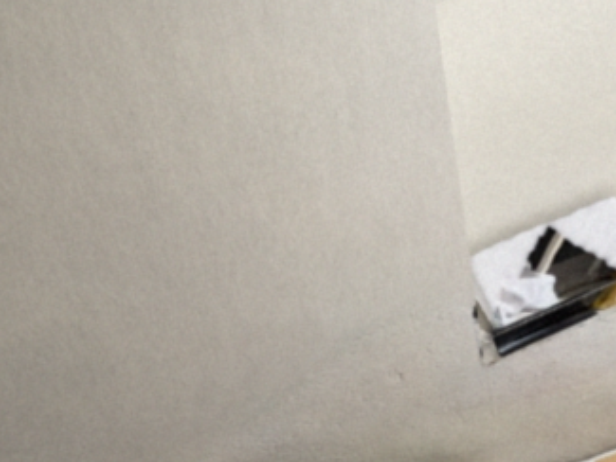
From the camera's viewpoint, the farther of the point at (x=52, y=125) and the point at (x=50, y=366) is the point at (x=50, y=366).
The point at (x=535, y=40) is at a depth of 2.08 m.
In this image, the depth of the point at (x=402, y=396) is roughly 2.26 m.
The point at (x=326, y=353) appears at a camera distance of 2.13 m.
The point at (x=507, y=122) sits 2.17 m from the camera.
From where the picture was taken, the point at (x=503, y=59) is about 2.08 m away.
